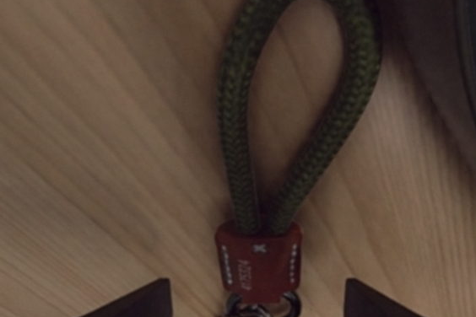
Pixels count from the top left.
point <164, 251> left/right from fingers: left by 3.2 cm
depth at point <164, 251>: 11.3 cm
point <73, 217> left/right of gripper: left
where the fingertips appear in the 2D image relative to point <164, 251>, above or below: below
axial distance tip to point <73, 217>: 1.0 cm
